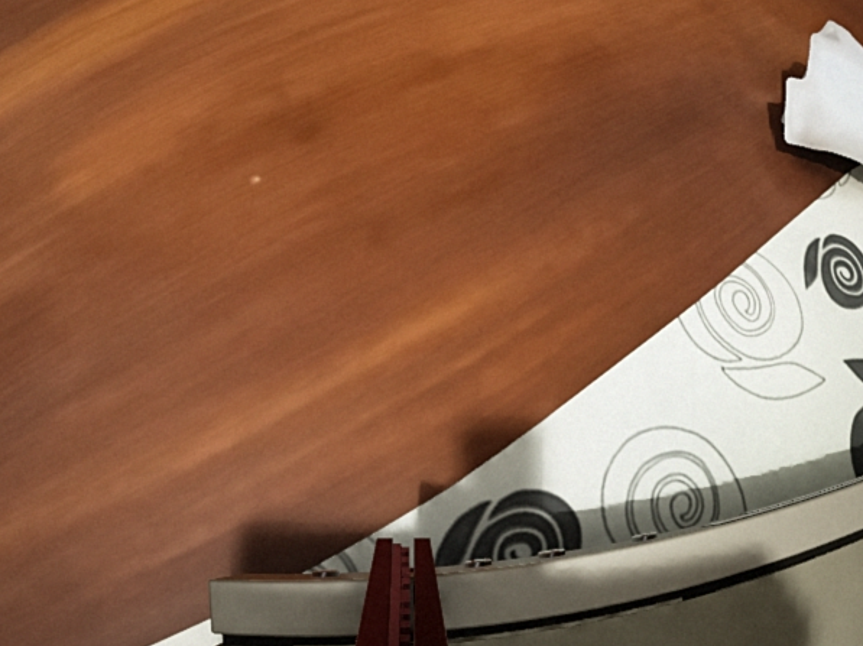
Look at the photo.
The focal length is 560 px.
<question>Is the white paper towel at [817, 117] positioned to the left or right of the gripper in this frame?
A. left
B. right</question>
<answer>B. right</answer>
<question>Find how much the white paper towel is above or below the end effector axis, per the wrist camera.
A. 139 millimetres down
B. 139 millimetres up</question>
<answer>B. 139 millimetres up</answer>
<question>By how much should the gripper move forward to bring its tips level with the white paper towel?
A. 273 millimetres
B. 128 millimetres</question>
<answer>B. 128 millimetres</answer>
